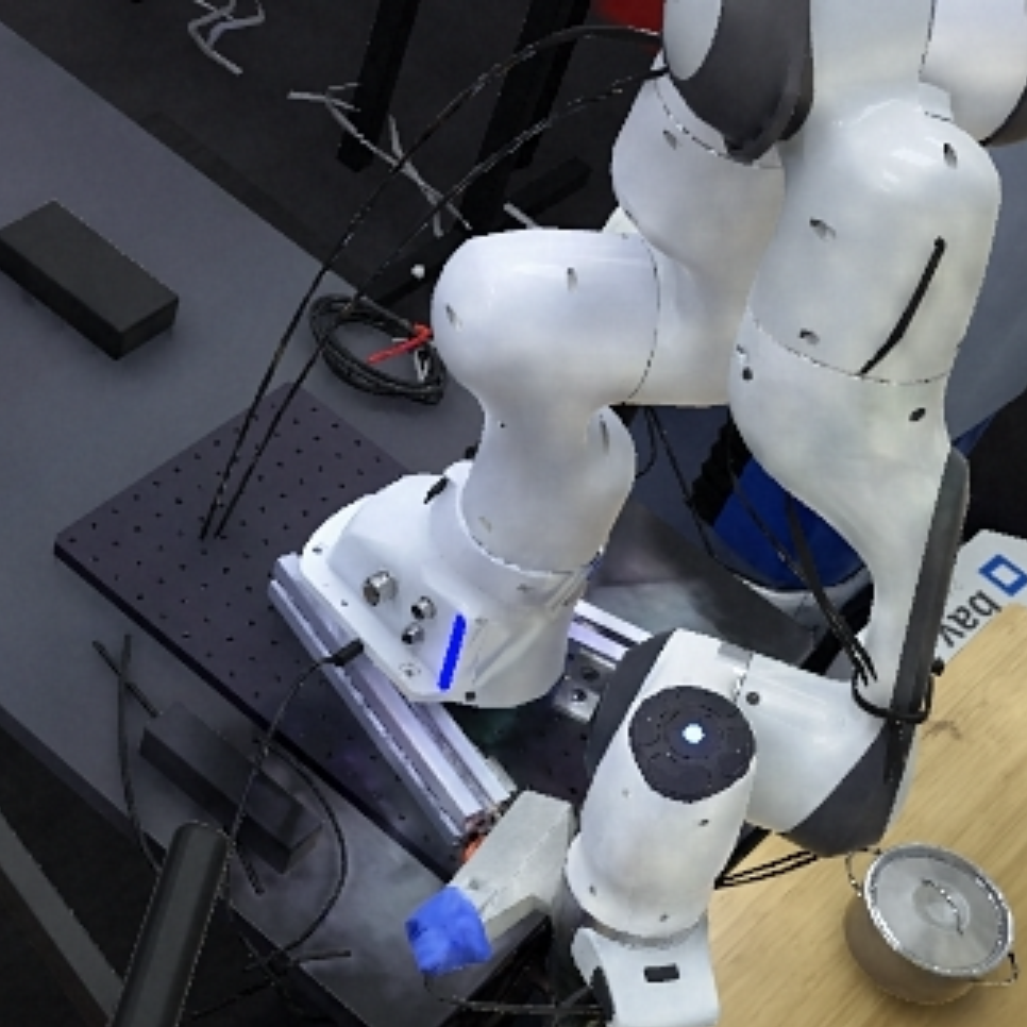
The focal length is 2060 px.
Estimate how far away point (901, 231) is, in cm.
98.6
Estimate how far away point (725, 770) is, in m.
1.105
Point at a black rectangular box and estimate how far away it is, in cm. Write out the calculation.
Pixel: (46, 266)
Edges: (13, 222), (155, 335)
Span in the image = √((155 − 13)² + (335 − 222)²) = 181 px
Real span ≈ 16.4 cm
Depth = focal length × real span / span in the image = 2060 × 16.4 / 181 = 186.7 cm
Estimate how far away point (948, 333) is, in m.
1.022
